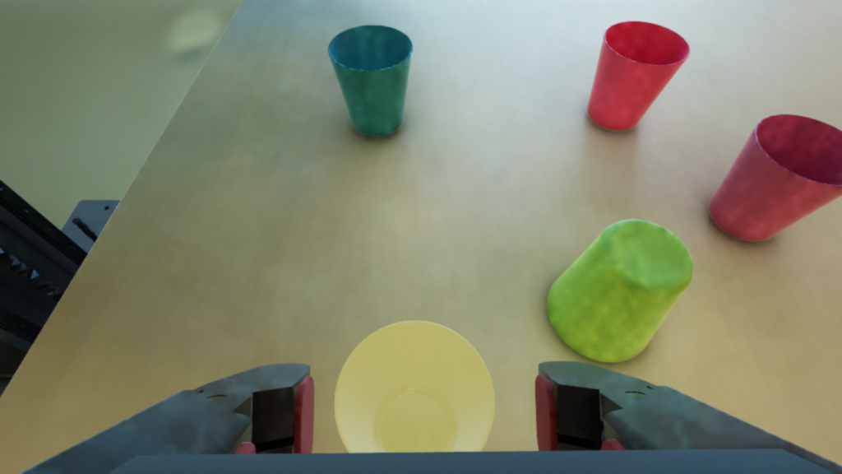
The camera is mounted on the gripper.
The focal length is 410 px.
which of the green plastic cup at pixel 616,296 and the teal plastic cup at pixel 376,97 does the camera see from farther away
Answer: the teal plastic cup
More than 0.029 metres wide: is that true of the green plastic cup at pixel 616,296?
Answer: yes
How wide must the gripper open to fit around the teal plastic cup at pixel 376,97? I need it in metres.
Answer: 0.067 metres
Between the teal plastic cup at pixel 376,97 and the pinkish-red plastic cup at pixel 622,84, how far is it? I need it in metres.
Answer: 0.229 metres
How far back from the lens is the pinkish-red plastic cup at pixel 622,84? I need it in metres.
Answer: 0.384 metres
